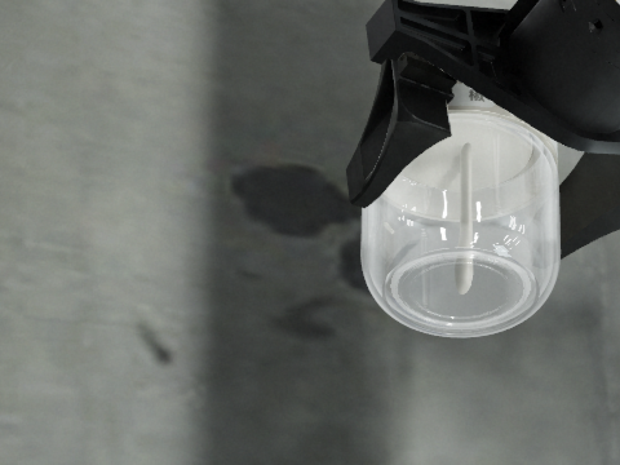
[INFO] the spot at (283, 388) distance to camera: 139 centimetres
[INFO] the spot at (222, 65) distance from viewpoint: 150 centimetres
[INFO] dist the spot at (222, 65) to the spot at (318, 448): 22 centimetres
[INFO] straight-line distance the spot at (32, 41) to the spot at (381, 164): 26 centimetres
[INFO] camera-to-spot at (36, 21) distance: 152 centimetres
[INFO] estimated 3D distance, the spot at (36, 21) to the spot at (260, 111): 12 centimetres
